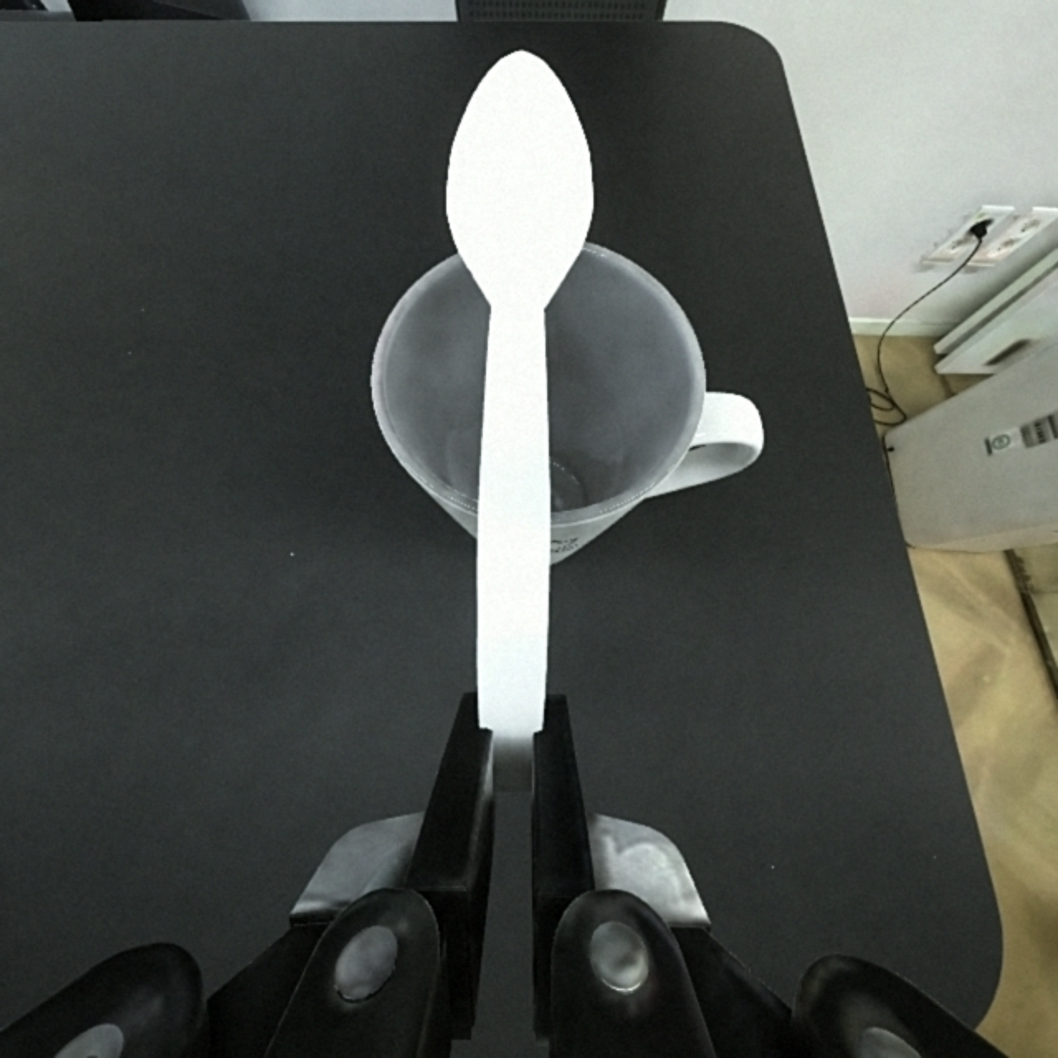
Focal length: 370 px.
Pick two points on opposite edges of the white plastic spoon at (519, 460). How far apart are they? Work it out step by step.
Real size: about 14.9 cm
Opposite edges: (519, 51), (519, 791)
Apparent size = 791 - 51 = 740 px
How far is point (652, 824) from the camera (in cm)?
18.1
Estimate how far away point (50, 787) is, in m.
0.183
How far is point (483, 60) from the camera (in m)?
0.312
